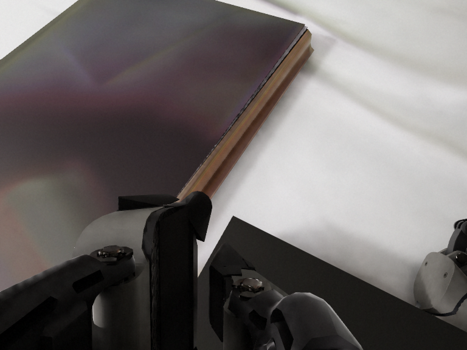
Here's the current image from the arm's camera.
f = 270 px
(1) how far left-right is the spot at pixel [326, 134] relative to the hand
(Unit: centimetres) Tell me briefly.
Solution: Best guess: 12.5 cm to the right.
(2) how far left-right is the spot at pixel [67, 229] relative to the hand
(Unit: centimetres) Tell me briefly.
Solution: Best guess: 15.8 cm to the left.
(3) how far left-right is the spot at pixel [428, 245] relative to the hand
(Unit: centimetres) Tell me briefly.
Solution: Best guess: 20.1 cm to the right.
(4) Compute the distance along the gripper's forward axis from the finger tips to the spot at pixel [428, 245]. (Unit: centimetres) Tell me briefly.
Solution: 14.9 cm ahead.
(5) how far ahead of the gripper tips is the spot at pixel [326, 134] along its axis
(Unit: centimetres) Tell me briefly.
Solution: Around 23.1 cm to go.
(6) Give the vertical distance between the gripper's pointing direction and the spot at pixel [326, 134] in the hand-mounted camera view. (Unit: centimetres) Tell me briefly.
Solution: 6.8 cm up.
(7) I'd like the distance from the camera to the spot at pixel [67, 229]. (Unit: centimetres) Answer in a sentence.
Solution: The depth is 27.3 cm.
